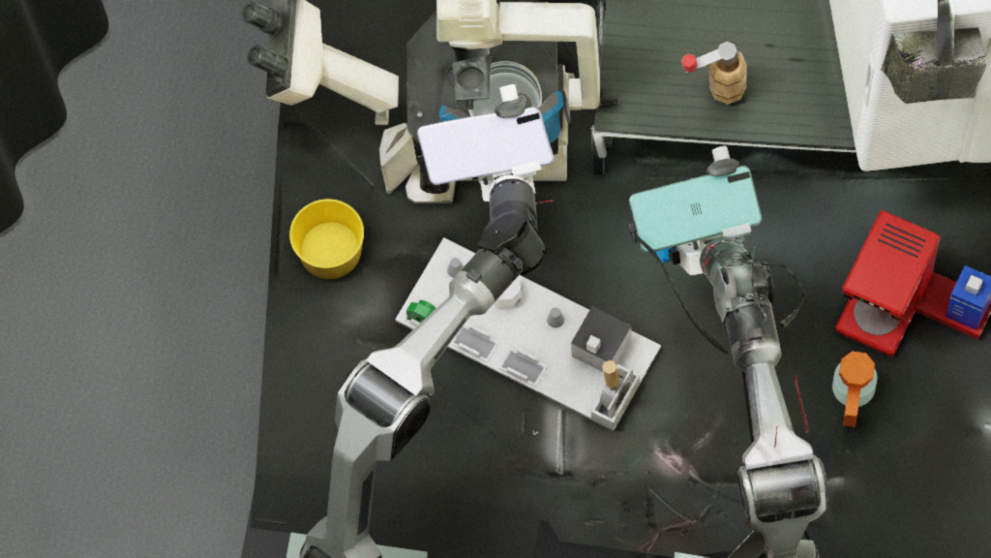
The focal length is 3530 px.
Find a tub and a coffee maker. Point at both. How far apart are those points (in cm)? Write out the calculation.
Tub: at (322, 228), depth ≈ 470.7 cm
Coffee maker: at (896, 267), depth ≈ 450.9 cm
Offset across the image ≈ 74.4 cm
Depth offset = 470.7 - 450.9 = 19.8 cm
Distance = √(offset across the image² + depth offset²) = √(74.4² + 19.8²) = 77.0 cm
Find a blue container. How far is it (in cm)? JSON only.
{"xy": [959, 308], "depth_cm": 457.4}
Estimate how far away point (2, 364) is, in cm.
544.2
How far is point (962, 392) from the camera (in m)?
4.60
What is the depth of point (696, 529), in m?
4.54
